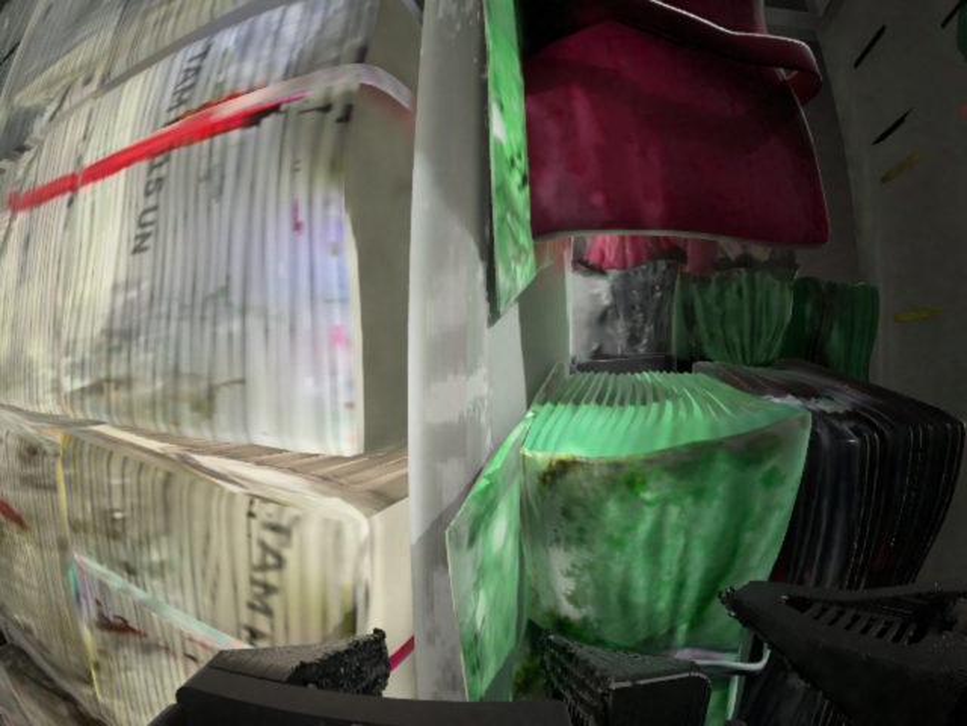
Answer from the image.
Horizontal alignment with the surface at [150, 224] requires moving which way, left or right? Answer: Left.
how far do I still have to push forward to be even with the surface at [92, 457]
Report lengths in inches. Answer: Approximately 2.1 in.
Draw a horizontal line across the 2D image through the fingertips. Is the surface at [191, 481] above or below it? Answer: Above.
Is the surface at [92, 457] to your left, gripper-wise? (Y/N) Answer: Y.
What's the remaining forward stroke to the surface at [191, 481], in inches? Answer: Approximately 1.4 in.
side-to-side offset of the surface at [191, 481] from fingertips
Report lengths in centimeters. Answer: Left: 12.2 cm.
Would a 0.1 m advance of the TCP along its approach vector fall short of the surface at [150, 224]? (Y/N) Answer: N.
